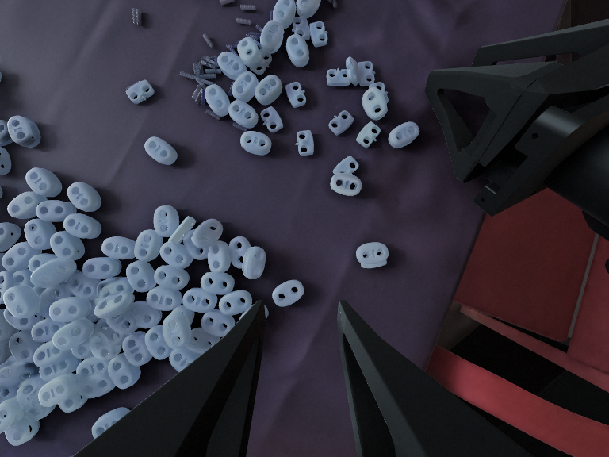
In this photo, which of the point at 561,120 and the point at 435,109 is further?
the point at 435,109

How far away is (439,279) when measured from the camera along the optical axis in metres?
0.16

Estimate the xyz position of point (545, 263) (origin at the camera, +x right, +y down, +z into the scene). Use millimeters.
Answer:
(414, 59, 372)

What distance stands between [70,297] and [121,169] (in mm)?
93

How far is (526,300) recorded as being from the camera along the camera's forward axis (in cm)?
36.7

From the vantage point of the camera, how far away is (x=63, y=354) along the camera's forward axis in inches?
5.64

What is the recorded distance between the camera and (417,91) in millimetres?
169

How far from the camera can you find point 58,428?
148 millimetres

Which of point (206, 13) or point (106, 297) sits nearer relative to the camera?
point (106, 297)

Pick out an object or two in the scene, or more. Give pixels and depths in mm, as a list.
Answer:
- white oval shell (281, 288): 150 mm
- cord lock shell (120, 372): 144 mm

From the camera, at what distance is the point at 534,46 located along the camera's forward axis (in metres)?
0.13

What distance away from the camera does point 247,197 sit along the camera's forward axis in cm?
16.1

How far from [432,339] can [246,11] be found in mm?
288

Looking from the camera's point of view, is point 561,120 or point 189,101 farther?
point 189,101

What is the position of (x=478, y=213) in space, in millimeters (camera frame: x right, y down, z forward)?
(131, -12, 163)

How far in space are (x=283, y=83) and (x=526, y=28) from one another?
20.1 centimetres

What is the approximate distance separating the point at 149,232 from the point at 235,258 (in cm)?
6.2

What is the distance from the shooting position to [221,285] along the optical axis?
155 millimetres
